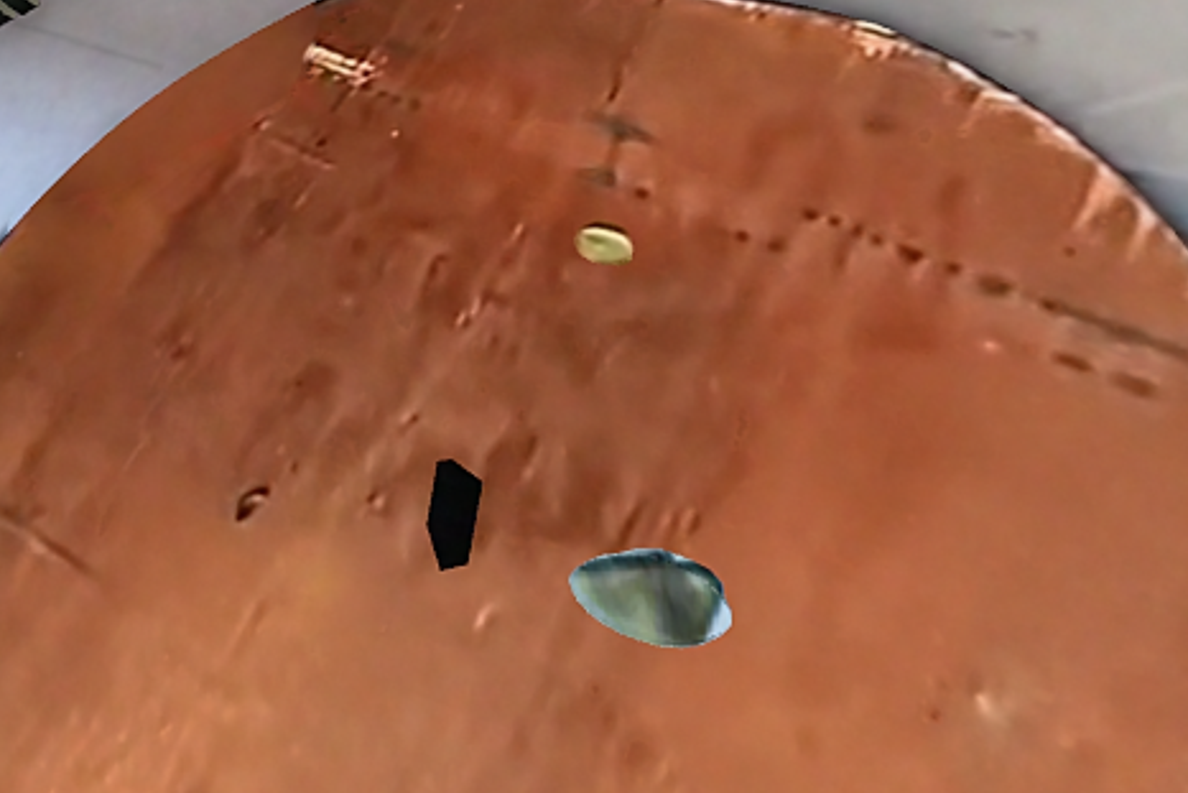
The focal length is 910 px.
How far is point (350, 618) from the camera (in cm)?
29.9
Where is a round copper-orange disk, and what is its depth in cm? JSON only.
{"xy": [1094, 791], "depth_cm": 25.7}
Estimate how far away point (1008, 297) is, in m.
0.305
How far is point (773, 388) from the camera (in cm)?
30.5
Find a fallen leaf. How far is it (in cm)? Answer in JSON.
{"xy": [674, 615], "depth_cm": 28.6}
